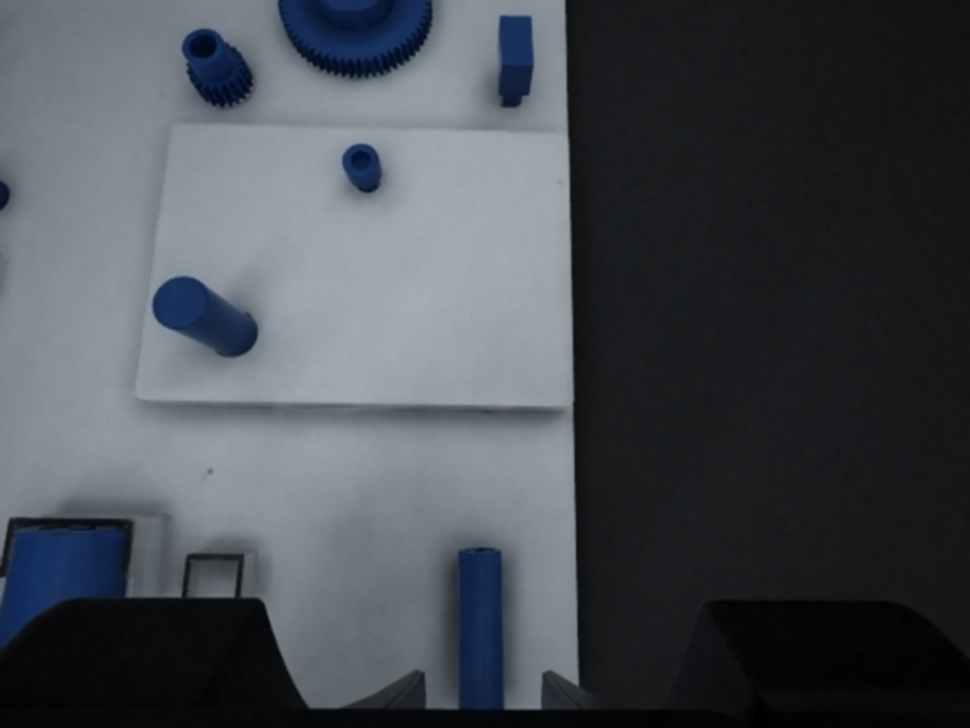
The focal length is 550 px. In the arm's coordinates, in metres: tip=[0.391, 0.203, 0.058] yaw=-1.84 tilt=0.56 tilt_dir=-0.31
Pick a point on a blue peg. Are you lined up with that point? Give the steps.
Blue peg: at (170, 305)
Where the gripper would land: (481, 652)
Gap right in the image: about -0.089 m
Gap up in the image: about 0.101 m
Image right, in the arm's axes = (cos(yaw), sin(yaw)) = (cos(-1.84), sin(-1.84)) = (-0.266, -0.964)
Image up, in the arm's axes = (-sin(yaw), cos(yaw)) = (0.964, -0.266)
Move = gap right * image right + gap up * image up = -0.089 * (-0.266, -0.964) + 0.101 * (0.964, -0.266) = (0.121, 0.059) m
Goal = tip + move = (0.391, 0.203) + (0.121, 0.059) = (0.512, 0.262) m
Length of the move = sqrt(0.121^2 + 0.059^2) = 0.135 m
Lined up (within 0.02 m)? 0.135 >= 0.02, so no
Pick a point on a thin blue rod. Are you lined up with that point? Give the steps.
Thin blue rod: at (473, 665)
Where the gripper would land: (481, 652)
Gap right in the image: about -0.002 m
Gap up in the image: about -0.004 m
Image right, in the arm's axes = (cos(yaw), sin(yaw)) = (cos(-1.84), sin(-1.84)) = (-0.266, -0.964)
Image up, in the arm's axes = (-sin(yaw), cos(yaw)) = (0.964, -0.266)
Move = gap right * image right + gap up * image up = -0.002 * (-0.266, -0.964) + (-0.004) * (0.964, -0.266) = (-0.003, 0.003) m
Goal = tip + move = (0.391, 0.203) + (-0.003, 0.003) = (0.388, 0.206) m
Length of the move = sqrt((-0.003)^2 + 0.003^2) = 0.004 m
Lined up (within 0.02 m)? 0.004 < 0.02, so yes
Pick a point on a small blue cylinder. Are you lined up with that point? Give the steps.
Small blue cylinder: at (358, 164)
Where the gripper would land: (481, 652)
Gap right in the image: about -0.044 m
Gap up in the image: about 0.162 m
Image right, in the arm's axes = (cos(yaw), sin(yaw)) = (cos(-1.84), sin(-1.84)) = (-0.266, -0.964)
Image up, in the arm's axes = (-sin(yaw), cos(yaw)) = (0.964, -0.266)
Move = gap right * image right + gap up * image up = -0.044 * (-0.266, -0.964) + 0.162 * (0.964, -0.266) = (0.168, -0.001) m
Goal = tip + move = (0.391, 0.203) + (0.168, -0.001) = (0.559, 0.202) m
Length of the move = sqrt(0.168^2 + (-0.001)^2) = 0.168 m
Lined up (within 0.02 m)? 0.168 >= 0.02, so no
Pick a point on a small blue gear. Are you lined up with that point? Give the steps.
Small blue gear: at (214, 75)
Where the gripper would land: (481, 652)
Gap right in the image: about -0.103 m
Gap up in the image: about 0.204 m
Image right, in the arm's axes = (cos(yaw), sin(yaw)) = (cos(-1.84), sin(-1.84)) = (-0.266, -0.964)
Image up, in the arm's axes = (-sin(yaw), cos(yaw)) = (0.964, -0.266)
Move = gap right * image right + gap up * image up = -0.103 * (-0.266, -0.964) + 0.204 * (0.964, -0.266) = (0.224, 0.045) m
Goal = tip + move = (0.391, 0.203) + (0.224, 0.045) = (0.615, 0.248) m
Length of the move = sqrt(0.224^2 + 0.045^2) = 0.228 m
Lined up (within 0.02 m)? 0.228 >= 0.02, so no
